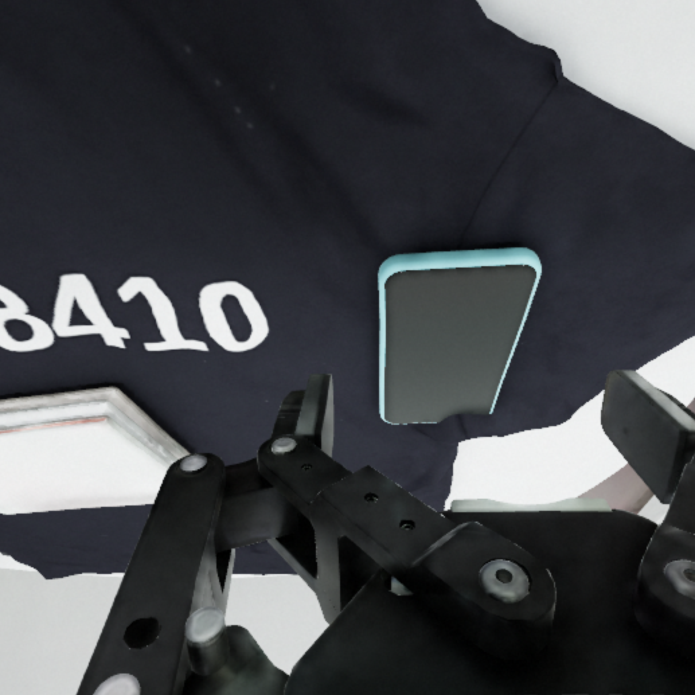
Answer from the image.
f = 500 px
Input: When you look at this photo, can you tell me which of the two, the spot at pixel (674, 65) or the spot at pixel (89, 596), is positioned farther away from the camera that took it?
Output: The spot at pixel (89, 596)
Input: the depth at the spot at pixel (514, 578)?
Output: 7 centimeters
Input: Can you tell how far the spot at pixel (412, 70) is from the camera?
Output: 15 centimeters
